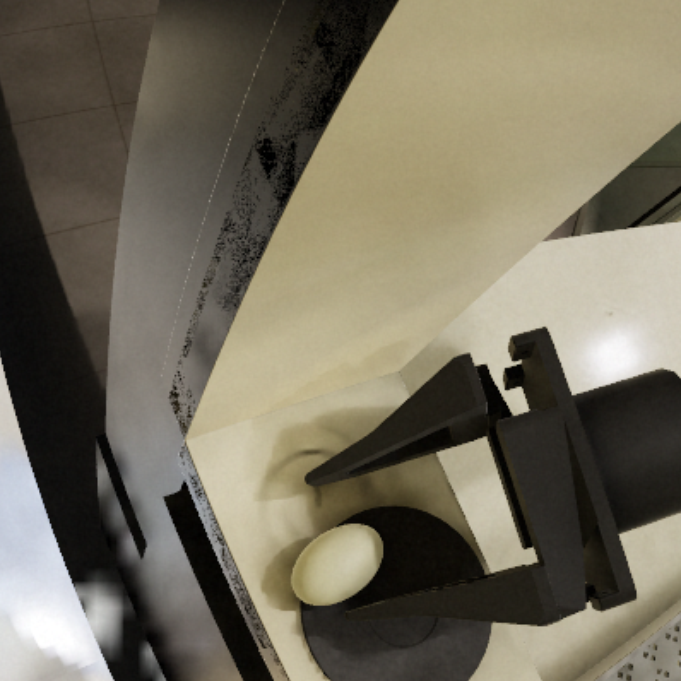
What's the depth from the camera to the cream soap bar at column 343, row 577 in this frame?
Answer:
9.5in
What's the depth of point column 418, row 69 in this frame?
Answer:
4.4in
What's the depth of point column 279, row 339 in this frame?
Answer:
8.4in
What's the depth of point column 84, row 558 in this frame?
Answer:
39.3in
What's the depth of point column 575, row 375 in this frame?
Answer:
18.6in
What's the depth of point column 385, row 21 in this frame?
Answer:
3.8in
